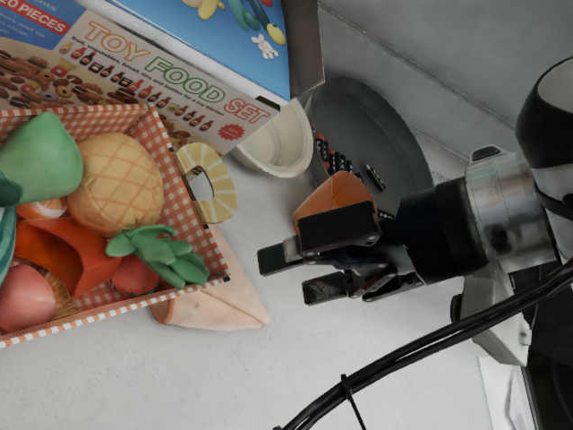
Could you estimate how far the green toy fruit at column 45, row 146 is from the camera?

65.4 cm.

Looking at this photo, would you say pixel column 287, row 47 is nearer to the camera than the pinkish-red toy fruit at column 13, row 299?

No.

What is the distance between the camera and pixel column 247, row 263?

92.7 cm.

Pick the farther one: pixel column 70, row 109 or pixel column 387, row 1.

Pixel column 387, row 1.

